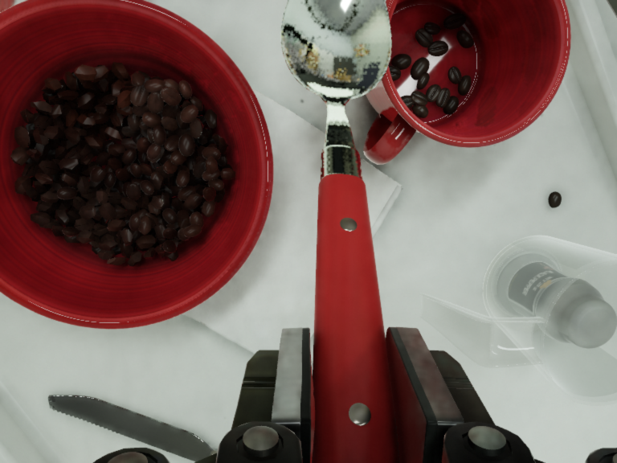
From the viewpoint of this photo, the spoon at (355, 404) is 4.1 in away.
From the viewpoint of this photo, the red mug at (523, 53) is 10.6 in away.
From the viewpoint of this photo, the knife at (121, 425) is 13.3 in away.
From the viewpoint of this photo, the surface at (26, 345) is 12.8 in away.
From the viewpoint of this photo, the surface at (269, 302) is 13.0 in away.
From the viewpoint of this photo, the surface at (339, 219) is 5.3 in away.
The depth of the surface at (338, 374) is 4.2 in.
